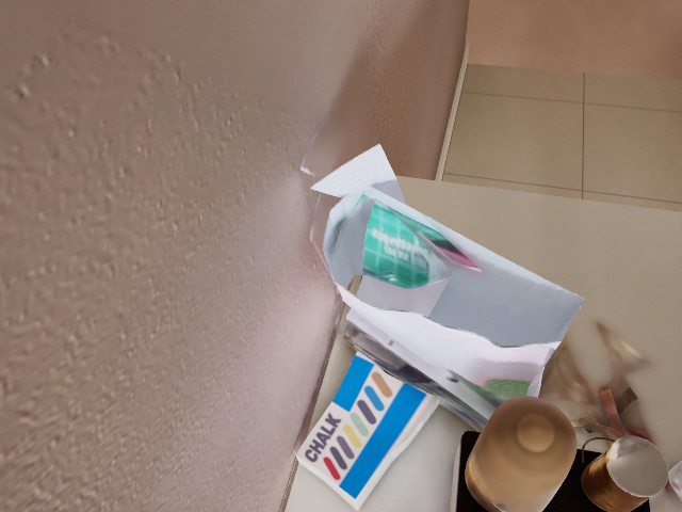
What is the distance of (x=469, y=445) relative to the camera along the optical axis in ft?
1.572

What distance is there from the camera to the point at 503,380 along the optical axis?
454 millimetres

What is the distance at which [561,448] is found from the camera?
1.190 ft

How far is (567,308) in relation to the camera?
1.319 ft

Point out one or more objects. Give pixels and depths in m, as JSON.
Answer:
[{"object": "small copper-gold cylinder", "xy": [628, 482], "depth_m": 0.396}, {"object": "white card", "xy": [369, 171], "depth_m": 0.446}, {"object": "reddish-brown ribbon", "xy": [614, 431], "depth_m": 0.525}, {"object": "green packet", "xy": [407, 259], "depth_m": 0.445}]

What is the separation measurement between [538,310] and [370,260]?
0.140 metres

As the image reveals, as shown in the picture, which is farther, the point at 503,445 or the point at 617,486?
the point at 617,486

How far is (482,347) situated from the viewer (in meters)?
0.396

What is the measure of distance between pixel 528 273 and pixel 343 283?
0.738 ft

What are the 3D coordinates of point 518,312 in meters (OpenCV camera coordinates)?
(0.148, 0.047, 0.450)

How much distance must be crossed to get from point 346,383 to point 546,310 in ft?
0.793

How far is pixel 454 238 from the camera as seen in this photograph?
17.39 inches

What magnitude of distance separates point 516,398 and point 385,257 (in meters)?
0.148

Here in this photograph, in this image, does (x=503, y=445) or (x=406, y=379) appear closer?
(x=503, y=445)

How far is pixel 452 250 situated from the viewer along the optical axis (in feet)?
1.497

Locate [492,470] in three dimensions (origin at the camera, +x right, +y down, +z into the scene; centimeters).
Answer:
(10.7, 15.2, 38.1)

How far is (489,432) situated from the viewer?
0.374 m

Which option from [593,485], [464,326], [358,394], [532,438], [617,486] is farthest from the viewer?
[358,394]
